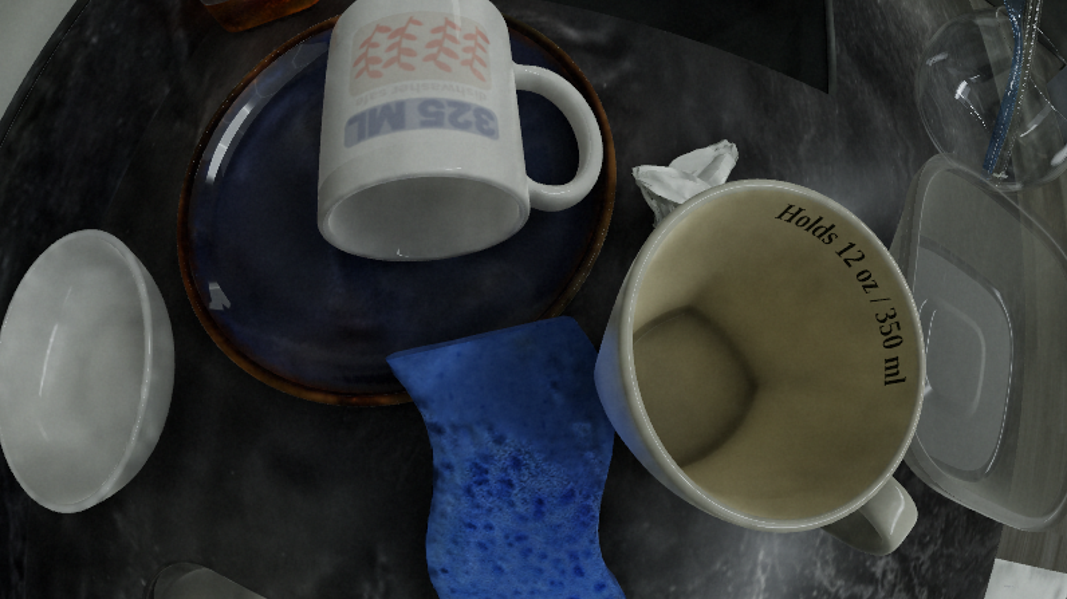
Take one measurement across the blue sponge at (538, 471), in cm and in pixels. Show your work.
Actual size ≈ 6.6 cm
Edges: (431, 492), (611, 457)
Apparent size = √((611 - 431)² + (492 - 457)²) = 183 px
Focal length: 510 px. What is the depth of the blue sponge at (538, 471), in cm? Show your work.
Distance = focal length × actual size / apparent size = 510 × 6.6 / 183 = 18.4 cm
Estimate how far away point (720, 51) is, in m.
0.252
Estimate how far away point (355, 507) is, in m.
0.215
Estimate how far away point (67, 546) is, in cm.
20.8
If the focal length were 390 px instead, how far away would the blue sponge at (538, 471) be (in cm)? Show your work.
Distance = focal length × actual size / apparent size = 390 × 6.6 / 183 = 14.1 cm
